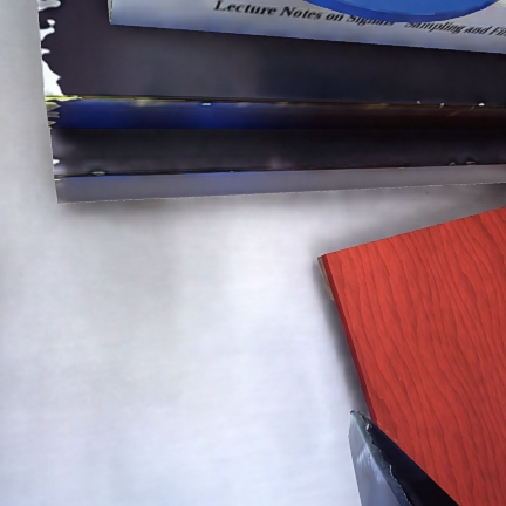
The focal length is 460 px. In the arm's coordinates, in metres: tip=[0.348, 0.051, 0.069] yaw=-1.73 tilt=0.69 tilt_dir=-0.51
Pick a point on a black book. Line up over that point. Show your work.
Black book: pixel (139, 63)
Going straight down, the gripper lands at: (127, 402)
Offset right in the image ≈ -0.001 m
Offset up in the image ≈ 0.096 m
Image right, in the arm's axes = (cos(yaw), sin(yaw)) = (cos(-1.73), sin(-1.73)) = (-0.159, -0.987)
Image up, in the arm's axes = (-sin(yaw), cos(yaw)) = (0.987, -0.159)
Move = offset right * image right + offset up * image up = -0.001 * (-0.159, -0.987) + 0.096 * (0.987, -0.159) = (0.095, -0.014) m
Goal = tip + move = (0.348, 0.051) + (0.095, -0.014) = (0.443, 0.037) m
Distance to move = sqrt(0.095^2 + (-0.014)^2) = 0.096 m
Lined up before the move (within 0.02 m)? 0.096 >= 0.02, so no
